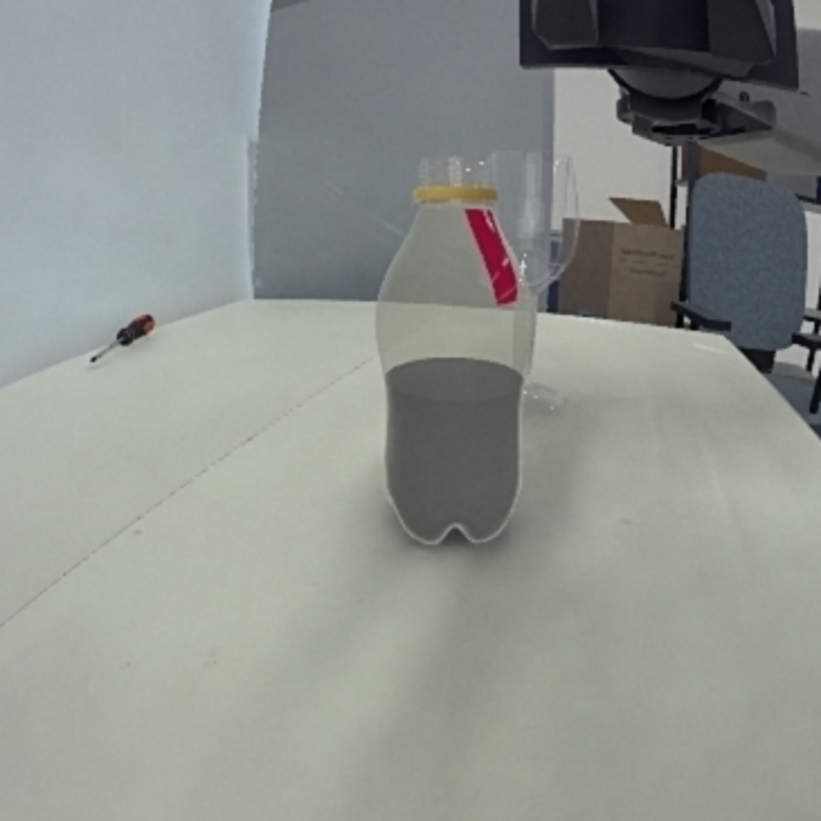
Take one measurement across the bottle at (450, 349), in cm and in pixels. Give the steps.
Actual size ≈ 5.6 cm
Opposite edges: (377, 349), (533, 349)
Size in pixels = 533 - 377 = 156 px
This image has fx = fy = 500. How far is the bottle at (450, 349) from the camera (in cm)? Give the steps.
Distance from the camera = focal length × actual size / size in pixels = 500 × 5.6 / 156 = 17.9 cm
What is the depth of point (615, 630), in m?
0.16
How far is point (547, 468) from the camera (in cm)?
27.1
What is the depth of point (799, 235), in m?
1.24
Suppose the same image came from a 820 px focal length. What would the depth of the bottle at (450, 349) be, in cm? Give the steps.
Distance from the camera = focal length × actual size / size in pixels = 820 × 5.6 / 156 = 29.4 cm
